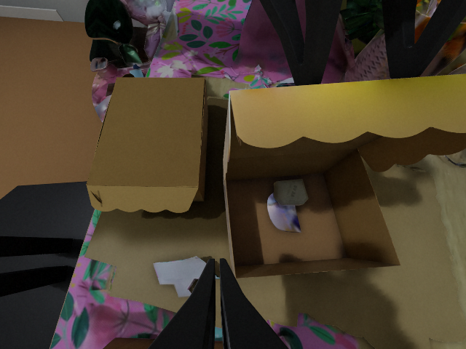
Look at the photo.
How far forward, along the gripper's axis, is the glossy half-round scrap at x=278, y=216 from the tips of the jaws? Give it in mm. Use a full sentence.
The along-axis distance from the fingertips to the glossy half-round scrap at x=278, y=216 works out to 123 mm.
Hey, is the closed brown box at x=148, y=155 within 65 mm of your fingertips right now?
no
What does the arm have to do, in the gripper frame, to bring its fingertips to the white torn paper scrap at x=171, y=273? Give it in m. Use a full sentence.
The hand-frame displacement from the fingertips to the white torn paper scrap at x=171, y=273 is 0.050 m to the left, 0.091 m down and 0.081 m forward.
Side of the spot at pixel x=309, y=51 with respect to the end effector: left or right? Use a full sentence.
The spot at pixel x=309, y=51 is positioned to the gripper's right.
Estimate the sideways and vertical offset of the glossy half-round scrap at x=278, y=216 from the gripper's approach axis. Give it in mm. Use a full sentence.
The sideways and vertical offset from the gripper's axis to the glossy half-round scrap at x=278, y=216 is 78 mm to the right and 44 mm down.
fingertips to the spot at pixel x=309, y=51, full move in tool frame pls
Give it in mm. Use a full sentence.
In the gripper's own frame, the offset from the fingertips to the spot at pixel x=309, y=51 is 42 mm to the right, 107 mm up and 18 mm forward.
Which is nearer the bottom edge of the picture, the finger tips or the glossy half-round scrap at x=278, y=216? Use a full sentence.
The finger tips are nearer the bottom of the picture than the glossy half-round scrap at x=278, y=216.
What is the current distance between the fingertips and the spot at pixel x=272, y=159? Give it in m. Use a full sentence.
The gap from the gripper tips to the spot at pixel x=272, y=159 is around 0.136 m.
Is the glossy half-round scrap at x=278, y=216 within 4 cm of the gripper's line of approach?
no
